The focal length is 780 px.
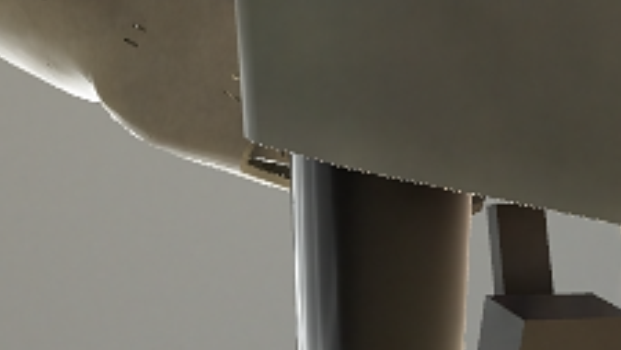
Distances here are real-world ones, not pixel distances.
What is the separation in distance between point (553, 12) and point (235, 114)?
284mm

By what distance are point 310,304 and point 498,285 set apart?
140 mm

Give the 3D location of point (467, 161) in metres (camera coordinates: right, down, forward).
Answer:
(0.022, -0.002, 0.107)

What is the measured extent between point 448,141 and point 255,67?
29 millimetres

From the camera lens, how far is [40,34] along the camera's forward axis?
44.7cm

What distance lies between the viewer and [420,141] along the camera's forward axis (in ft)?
0.354

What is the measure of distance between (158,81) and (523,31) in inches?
12.54

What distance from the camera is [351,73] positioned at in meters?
0.106

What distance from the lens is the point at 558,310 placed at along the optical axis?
24.2 cm

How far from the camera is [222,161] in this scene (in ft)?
1.216

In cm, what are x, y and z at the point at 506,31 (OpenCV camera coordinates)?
(2.4, -1.8, 9.6)

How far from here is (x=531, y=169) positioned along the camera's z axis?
10.4 cm

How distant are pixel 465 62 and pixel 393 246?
0.036 meters

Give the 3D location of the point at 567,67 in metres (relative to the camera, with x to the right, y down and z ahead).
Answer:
(0.032, -0.013, 0.095)

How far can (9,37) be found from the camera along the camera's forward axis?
1.530ft

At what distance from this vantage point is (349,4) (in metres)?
0.101

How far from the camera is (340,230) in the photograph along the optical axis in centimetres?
12.4
